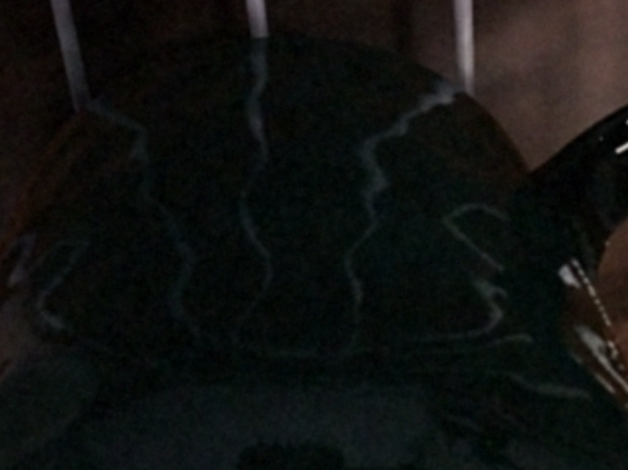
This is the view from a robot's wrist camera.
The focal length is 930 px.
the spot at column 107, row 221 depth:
9.8 centimetres.
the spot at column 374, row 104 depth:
11.8 centimetres.
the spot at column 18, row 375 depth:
7.8 centimetres.
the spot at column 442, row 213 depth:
9.7 centimetres.
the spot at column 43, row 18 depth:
16.2 centimetres.
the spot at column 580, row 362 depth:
8.3 centimetres.
